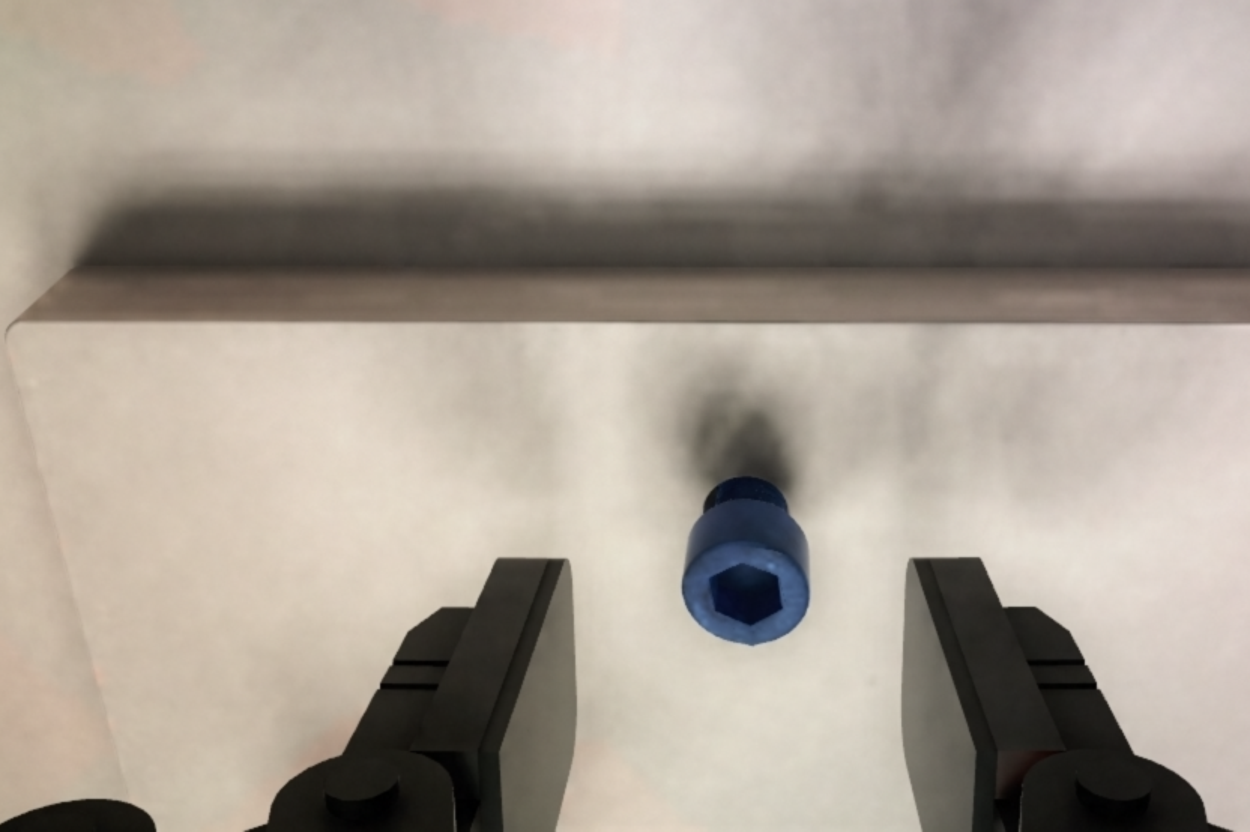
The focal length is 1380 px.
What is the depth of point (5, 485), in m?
0.164
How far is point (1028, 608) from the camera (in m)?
0.131
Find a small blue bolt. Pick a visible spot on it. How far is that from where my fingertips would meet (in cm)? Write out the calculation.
Where the fingertips would meet: at (738, 673), depth ≈ 13.3 cm
Small blue bolt: at (741, 539), depth ≈ 13.4 cm
Ahead = object depth − fingertip depth = 13.4 − 13.3 = 0.1 cm
Right of the fingertips ≈ 0.0 cm
Down from the fingertips ≈ -1.3 cm
Total distance = √(ahead² + right² + down²) = √(0.1² + 0.0² + (-1.3)²) = 1.3 cm
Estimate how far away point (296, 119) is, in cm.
14.4
